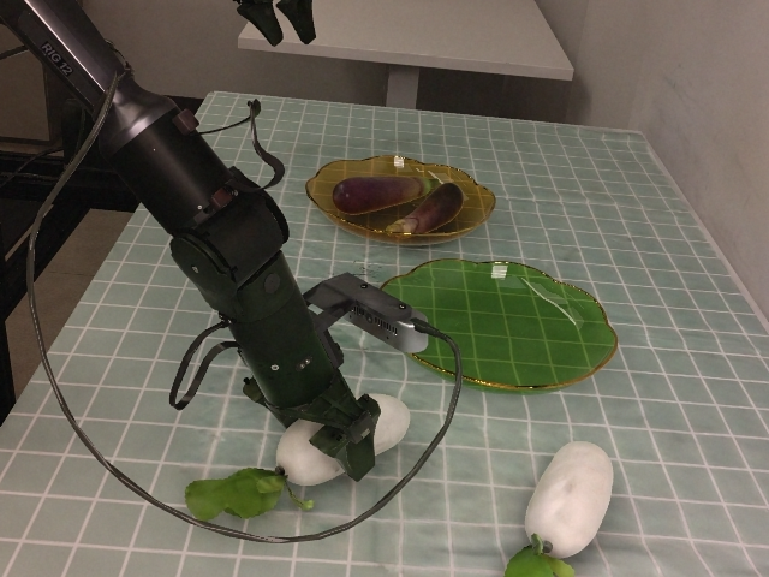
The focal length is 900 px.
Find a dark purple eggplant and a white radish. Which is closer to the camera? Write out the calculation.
Dark purple eggplant: at (442, 203), depth: about 115.6 cm
White radish: at (548, 522), depth: about 66.8 cm
Depths: 66.8 < 115.6
Closer to the camera: white radish
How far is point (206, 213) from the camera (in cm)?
56.9
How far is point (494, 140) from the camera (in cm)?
149.9
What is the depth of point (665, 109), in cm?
153.2
